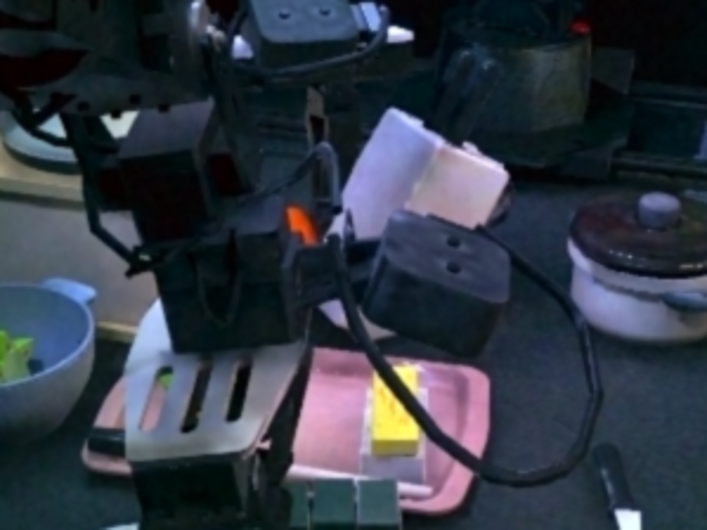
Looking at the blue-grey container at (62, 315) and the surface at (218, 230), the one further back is the blue-grey container at (62, 315).
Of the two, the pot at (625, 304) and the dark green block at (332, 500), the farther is the pot.
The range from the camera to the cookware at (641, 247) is 90.2 cm.
